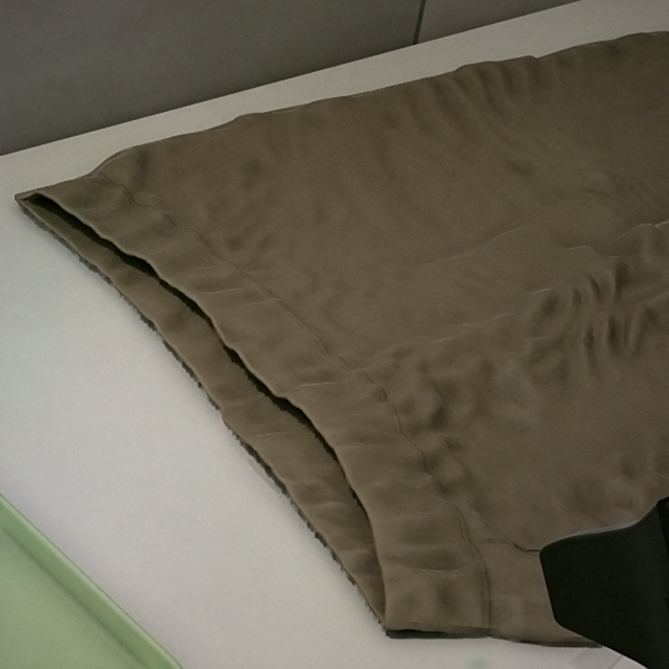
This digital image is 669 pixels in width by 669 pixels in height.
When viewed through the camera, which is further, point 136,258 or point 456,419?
point 136,258

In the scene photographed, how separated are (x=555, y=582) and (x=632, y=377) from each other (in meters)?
0.516

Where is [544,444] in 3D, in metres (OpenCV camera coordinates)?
(0.094, 0.049, 1.017)

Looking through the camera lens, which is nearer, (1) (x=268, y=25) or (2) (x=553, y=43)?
(1) (x=268, y=25)

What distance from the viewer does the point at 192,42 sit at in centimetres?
122.4

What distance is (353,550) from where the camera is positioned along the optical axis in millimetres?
925

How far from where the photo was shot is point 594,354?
107.5 cm

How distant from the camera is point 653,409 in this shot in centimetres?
104.9

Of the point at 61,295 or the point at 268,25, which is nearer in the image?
the point at 61,295

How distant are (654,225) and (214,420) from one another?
0.982 feet

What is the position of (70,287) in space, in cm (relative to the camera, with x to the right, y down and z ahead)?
(-12.4, -2.2, 106.6)

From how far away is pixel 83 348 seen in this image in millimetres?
1027

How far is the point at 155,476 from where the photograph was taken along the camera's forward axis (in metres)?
0.959

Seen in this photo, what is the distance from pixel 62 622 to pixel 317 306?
0.250m

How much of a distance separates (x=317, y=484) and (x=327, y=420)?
0.101 ft

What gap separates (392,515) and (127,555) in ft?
0.361

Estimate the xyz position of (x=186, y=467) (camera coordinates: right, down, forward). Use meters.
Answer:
(-0.063, 0.057, 0.967)

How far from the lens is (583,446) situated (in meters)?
1.022

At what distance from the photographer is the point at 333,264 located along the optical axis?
3.628 feet

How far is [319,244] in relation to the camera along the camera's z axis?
112.1 centimetres

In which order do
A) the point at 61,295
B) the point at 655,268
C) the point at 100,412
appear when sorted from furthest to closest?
the point at 655,268 → the point at 61,295 → the point at 100,412

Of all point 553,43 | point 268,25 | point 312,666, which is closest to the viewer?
point 312,666

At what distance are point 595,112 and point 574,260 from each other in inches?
6.47
